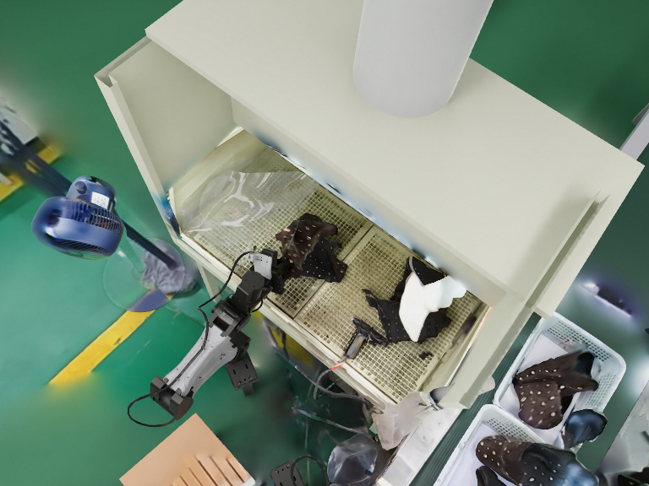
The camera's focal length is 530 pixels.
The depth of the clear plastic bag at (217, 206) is 1.84 meters.
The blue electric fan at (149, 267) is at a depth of 2.48 meters.
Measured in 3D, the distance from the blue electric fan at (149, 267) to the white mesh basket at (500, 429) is 1.66 meters.
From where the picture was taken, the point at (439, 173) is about 1.04 meters away.
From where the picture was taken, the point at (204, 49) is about 1.12 meters away.
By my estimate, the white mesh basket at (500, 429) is 1.66 meters from the camera.
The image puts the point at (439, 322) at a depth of 1.71 meters.
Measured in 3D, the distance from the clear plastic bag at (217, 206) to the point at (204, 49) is 0.78 meters.
